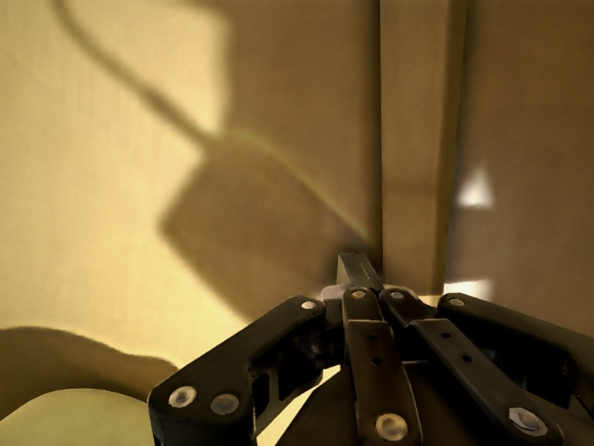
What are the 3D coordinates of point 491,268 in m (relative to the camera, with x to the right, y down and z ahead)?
(0.084, 0.019, 0.159)

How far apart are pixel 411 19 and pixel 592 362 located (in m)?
0.120

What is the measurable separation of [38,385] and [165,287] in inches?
5.01

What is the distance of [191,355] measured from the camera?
0.207 meters

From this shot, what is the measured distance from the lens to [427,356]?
9.4 centimetres

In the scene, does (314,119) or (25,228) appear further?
(25,228)

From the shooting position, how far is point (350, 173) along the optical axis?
160 millimetres

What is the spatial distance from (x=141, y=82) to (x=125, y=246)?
0.273 feet

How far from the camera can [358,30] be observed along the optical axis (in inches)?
5.69

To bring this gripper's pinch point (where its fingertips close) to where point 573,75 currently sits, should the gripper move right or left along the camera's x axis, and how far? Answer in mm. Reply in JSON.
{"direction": "right", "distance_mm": 75}

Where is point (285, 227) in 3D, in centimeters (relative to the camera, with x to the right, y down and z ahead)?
(-0.5, 0.2, 17.4)

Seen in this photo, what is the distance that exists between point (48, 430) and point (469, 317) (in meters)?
0.209

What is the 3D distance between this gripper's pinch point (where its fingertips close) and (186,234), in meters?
0.083

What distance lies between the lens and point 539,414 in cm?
7.1

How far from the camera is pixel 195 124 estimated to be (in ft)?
0.554

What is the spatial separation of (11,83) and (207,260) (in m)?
0.130

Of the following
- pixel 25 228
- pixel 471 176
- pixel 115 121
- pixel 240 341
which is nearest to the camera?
pixel 240 341

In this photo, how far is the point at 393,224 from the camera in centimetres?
15.6

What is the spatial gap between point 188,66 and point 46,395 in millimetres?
214

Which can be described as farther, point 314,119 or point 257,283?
point 257,283

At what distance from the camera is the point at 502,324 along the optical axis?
10.8 cm

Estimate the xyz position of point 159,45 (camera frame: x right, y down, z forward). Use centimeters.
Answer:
(-6.0, -7.8, 16.2)

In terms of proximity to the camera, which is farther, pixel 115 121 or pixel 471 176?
pixel 115 121

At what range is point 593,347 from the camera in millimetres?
97

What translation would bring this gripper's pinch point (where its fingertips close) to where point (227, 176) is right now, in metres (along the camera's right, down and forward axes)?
(-0.057, -0.045, 0.002)

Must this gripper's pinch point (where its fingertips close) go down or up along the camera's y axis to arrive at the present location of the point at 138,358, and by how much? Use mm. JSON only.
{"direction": "down", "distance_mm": 56}

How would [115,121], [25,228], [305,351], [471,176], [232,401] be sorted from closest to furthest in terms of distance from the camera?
[232,401] → [305,351] → [471,176] → [115,121] → [25,228]
